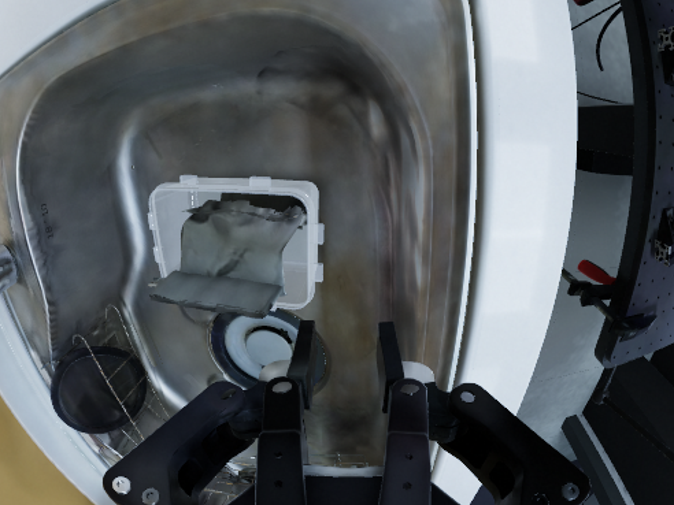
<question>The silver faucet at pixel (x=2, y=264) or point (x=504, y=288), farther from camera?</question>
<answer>the silver faucet at pixel (x=2, y=264)</answer>
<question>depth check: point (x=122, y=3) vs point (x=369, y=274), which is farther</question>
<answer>point (x=369, y=274)</answer>
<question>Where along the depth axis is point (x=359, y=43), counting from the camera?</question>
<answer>approximately 13.8 cm</answer>
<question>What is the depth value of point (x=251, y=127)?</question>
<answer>approximately 32.0 cm</answer>
